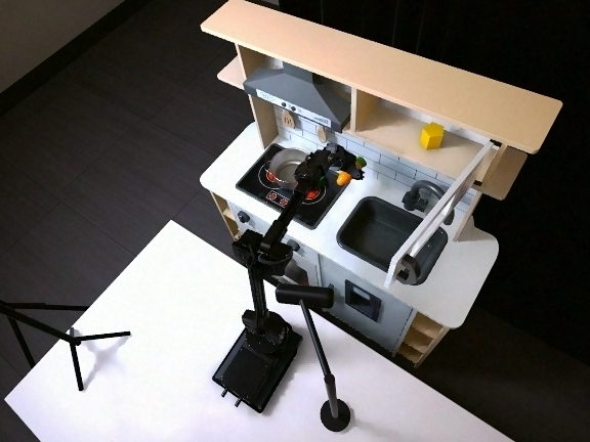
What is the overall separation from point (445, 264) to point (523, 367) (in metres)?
0.666

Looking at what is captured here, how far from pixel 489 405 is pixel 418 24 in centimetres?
138.0

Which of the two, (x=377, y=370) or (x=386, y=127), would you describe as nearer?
(x=386, y=127)

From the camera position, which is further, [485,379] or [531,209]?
[531,209]

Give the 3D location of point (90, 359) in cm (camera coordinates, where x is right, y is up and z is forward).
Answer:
(-54.4, -36.8, 105.7)

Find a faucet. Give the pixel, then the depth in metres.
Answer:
[435,188], 0.915 metres

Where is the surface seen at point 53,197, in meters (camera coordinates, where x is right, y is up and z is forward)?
(-1.171, 0.112, 1.924)

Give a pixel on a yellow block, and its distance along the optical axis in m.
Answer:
[429, 136], 0.787 m

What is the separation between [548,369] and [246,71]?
4.350ft

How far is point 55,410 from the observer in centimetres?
99.9

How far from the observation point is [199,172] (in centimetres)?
191.2

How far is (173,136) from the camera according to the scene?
2.051m

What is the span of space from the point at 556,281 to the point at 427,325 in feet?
2.326

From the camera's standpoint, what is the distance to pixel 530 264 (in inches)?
59.68

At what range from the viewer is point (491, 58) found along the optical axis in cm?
143.9

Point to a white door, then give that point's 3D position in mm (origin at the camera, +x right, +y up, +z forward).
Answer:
[409,262], at (168, -61, 598)

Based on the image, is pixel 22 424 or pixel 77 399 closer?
pixel 77 399

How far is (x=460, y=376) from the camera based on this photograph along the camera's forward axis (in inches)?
53.20

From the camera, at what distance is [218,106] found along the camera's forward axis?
212.7 centimetres

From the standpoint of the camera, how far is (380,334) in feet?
4.192
